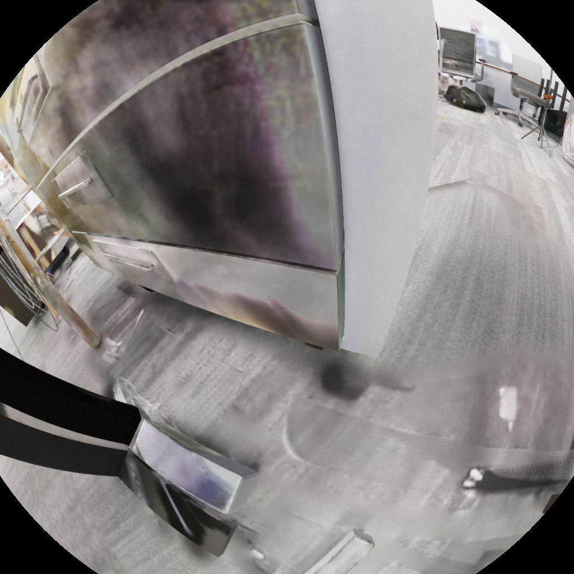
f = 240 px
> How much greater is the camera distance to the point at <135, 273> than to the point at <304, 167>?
about 9.9 inches
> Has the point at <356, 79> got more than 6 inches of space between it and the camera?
no
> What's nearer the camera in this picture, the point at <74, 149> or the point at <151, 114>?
the point at <151, 114>
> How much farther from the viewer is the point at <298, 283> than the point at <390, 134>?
about 3.8 inches
